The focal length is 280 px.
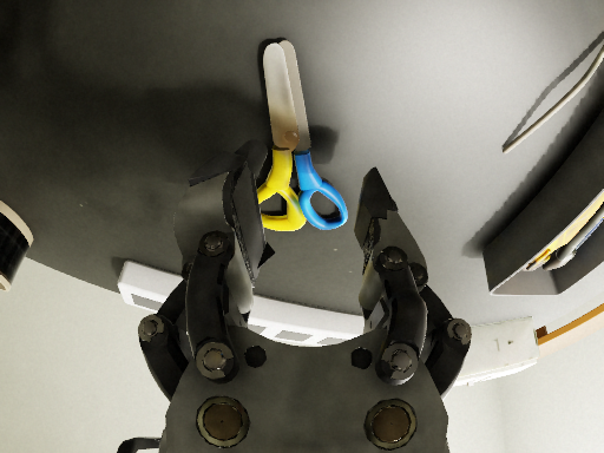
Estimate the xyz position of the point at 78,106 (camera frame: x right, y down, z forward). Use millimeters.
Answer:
(-127, -68, 115)

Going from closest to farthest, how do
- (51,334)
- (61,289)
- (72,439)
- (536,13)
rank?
(536,13) → (72,439) → (51,334) → (61,289)

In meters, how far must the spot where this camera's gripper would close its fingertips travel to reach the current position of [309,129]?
0.027

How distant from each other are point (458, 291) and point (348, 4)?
294 mm

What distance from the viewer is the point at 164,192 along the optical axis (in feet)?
0.559

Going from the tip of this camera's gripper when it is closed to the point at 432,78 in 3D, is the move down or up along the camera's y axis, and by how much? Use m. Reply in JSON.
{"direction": "up", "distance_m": 0.046}

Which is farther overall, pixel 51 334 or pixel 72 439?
pixel 51 334

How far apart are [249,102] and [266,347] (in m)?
0.106

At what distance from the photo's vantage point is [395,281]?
76mm

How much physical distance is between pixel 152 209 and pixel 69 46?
12.5 cm

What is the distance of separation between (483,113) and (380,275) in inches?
4.20

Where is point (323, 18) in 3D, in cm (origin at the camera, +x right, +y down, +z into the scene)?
(0.9, -8.3, 9.1)

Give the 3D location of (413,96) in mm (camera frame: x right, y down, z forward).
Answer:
(52, -61, 115)

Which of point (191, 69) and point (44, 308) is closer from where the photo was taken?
point (191, 69)

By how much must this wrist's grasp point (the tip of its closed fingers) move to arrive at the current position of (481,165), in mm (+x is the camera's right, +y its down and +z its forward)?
(103, -15, 14)

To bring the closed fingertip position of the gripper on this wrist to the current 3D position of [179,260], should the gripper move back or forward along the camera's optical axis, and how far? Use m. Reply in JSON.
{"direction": "forward", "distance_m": 0.108}

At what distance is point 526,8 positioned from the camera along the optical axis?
0.069m

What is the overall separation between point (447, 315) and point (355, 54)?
10.7 cm

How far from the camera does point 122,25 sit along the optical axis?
85 millimetres

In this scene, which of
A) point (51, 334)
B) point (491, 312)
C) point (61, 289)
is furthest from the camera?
point (61, 289)

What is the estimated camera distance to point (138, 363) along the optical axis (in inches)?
39.54

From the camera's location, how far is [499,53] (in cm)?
9.0

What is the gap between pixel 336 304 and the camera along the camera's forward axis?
29.8 centimetres

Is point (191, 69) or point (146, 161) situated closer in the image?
point (191, 69)

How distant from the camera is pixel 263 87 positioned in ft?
0.382

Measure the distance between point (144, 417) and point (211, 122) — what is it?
1301 millimetres

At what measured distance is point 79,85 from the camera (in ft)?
0.345
